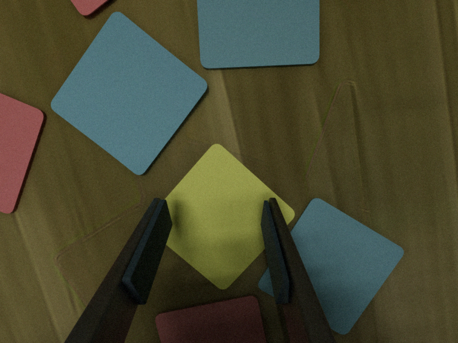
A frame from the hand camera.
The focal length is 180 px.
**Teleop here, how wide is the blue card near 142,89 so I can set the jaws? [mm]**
about 76 millimeters

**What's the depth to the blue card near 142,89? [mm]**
about 115 millimeters

